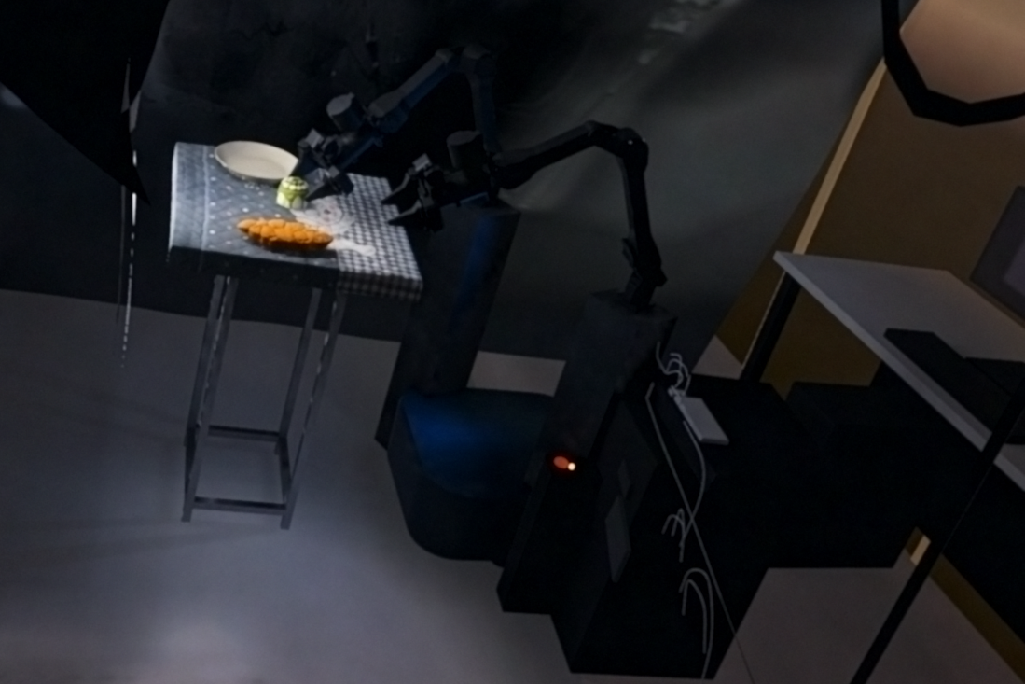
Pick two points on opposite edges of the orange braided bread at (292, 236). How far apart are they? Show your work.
Real size ≈ 18.5 cm
Opposite edges: (238, 228), (331, 242)
Size in the image = sqrt((331 - 238)^2 + (242 - 228)^2) = 94 px
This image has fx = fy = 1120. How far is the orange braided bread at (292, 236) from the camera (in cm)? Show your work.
Depth = focal length * real size / size in the image = 1120 * 18.5 / 94 = 220.4 cm
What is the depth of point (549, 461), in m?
2.425
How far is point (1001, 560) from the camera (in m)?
2.772
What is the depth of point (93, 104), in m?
2.348
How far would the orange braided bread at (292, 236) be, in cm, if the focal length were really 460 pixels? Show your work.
Depth = focal length * real size / size in the image = 460 * 18.5 / 94 = 90.5 cm
